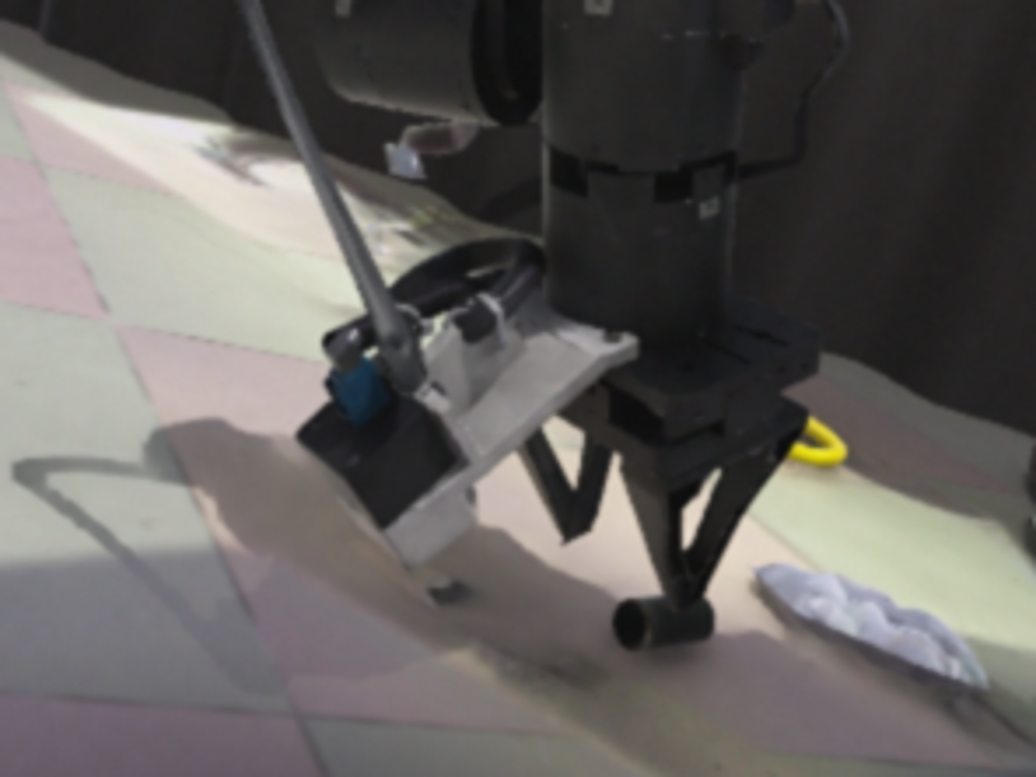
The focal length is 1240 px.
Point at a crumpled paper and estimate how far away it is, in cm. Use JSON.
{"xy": [831, 596], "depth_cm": 50.1}
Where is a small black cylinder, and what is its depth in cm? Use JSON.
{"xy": [635, 631], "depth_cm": 44.5}
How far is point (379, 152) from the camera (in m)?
1.24
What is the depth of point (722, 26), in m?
0.32
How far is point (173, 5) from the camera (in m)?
1.32
